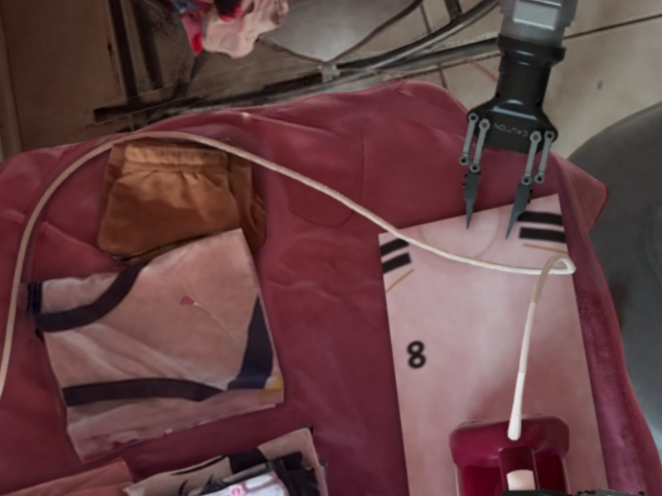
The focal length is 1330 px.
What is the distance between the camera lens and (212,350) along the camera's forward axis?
133.8 cm

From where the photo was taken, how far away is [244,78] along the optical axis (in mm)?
1986

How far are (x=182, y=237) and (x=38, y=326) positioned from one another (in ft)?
0.56

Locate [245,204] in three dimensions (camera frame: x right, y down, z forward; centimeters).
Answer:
(-8.9, -4.5, 138.3)

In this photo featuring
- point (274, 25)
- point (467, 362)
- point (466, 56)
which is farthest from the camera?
point (466, 56)

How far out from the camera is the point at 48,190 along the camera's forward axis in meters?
1.41

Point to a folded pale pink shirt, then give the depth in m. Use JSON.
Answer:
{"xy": [127, 379], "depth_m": 1.333}

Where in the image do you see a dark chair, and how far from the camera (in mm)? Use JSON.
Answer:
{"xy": [364, 5], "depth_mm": 1805}

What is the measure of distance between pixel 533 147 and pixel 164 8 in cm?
64.5

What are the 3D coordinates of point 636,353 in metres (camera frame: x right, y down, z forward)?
(0.401, 0.138, 1.738)

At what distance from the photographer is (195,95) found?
2.04 metres

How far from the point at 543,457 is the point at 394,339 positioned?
0.653 ft

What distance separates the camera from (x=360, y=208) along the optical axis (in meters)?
1.31

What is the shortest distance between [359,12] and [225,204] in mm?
546

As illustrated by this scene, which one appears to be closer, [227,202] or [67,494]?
[67,494]

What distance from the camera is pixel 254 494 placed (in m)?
1.20

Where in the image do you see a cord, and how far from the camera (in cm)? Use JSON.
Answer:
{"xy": [543, 272], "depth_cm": 111.1}

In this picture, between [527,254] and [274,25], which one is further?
[274,25]

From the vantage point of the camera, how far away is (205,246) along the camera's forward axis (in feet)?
4.48

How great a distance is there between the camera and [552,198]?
1.36 m
